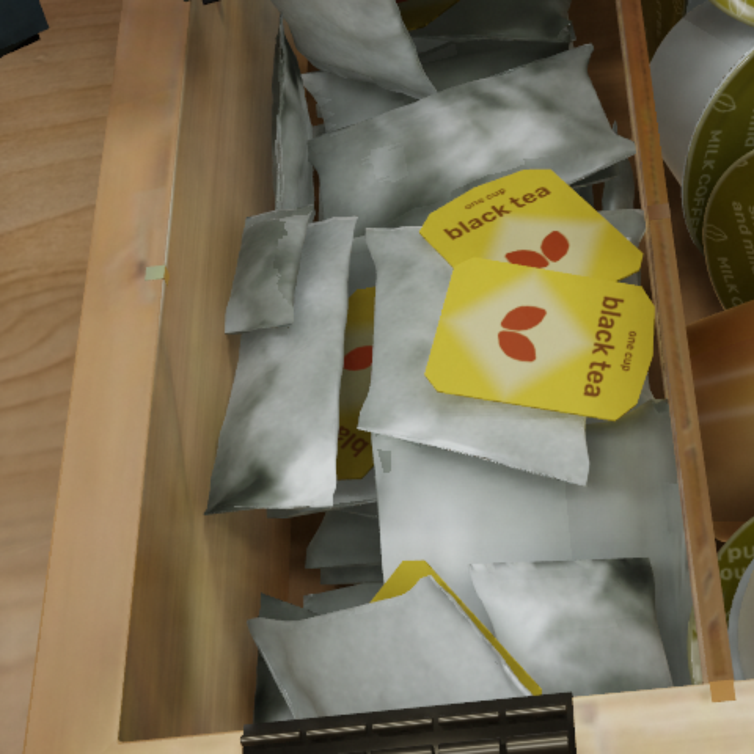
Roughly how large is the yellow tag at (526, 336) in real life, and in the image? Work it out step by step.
Real span ≈ 3.2 cm
Opposite edges: (438, 321), (651, 358)
Span in pixels = √((651 - 438)² + (358 - 321)²) = 216 px
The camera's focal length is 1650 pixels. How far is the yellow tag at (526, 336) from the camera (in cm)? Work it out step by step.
Depth = focal length · real span / span in pixels = 1650 · 3.2 / 216 = 24.4 cm
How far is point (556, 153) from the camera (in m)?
0.288
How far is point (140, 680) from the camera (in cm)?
19.7
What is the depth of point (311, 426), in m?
0.233
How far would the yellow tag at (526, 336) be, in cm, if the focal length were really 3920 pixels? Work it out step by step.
Depth = focal length · real span / span in pixels = 3920 · 3.2 / 216 = 58.1 cm
